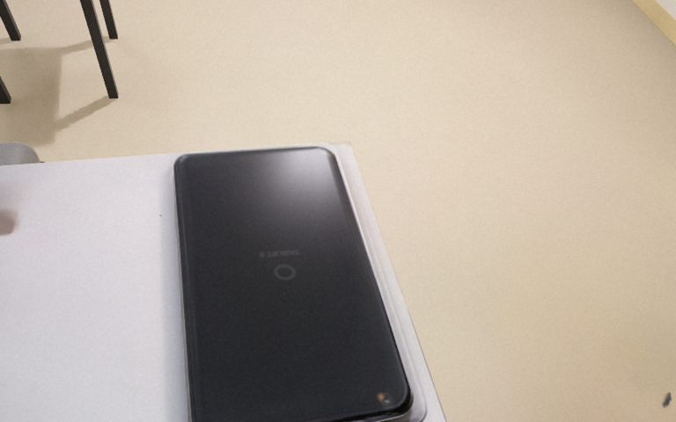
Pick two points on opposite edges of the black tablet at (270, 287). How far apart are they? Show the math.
Actual span ≈ 13.1 cm
Opposite edges: (182, 293), (378, 280)
Span in the image = √((378 - 182)² + (293 - 280)²) = 196 px
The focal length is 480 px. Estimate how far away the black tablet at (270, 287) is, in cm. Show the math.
Distance from the camera = focal length · actual span / span in the image = 480 · 13.1 / 196 = 32.1 cm
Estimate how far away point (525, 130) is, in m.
1.600
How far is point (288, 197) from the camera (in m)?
0.364
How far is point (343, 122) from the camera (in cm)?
148.5
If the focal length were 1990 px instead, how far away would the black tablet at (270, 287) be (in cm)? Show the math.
Distance from the camera = focal length · actual span / span in the image = 1990 · 13.1 / 196 = 133.0 cm
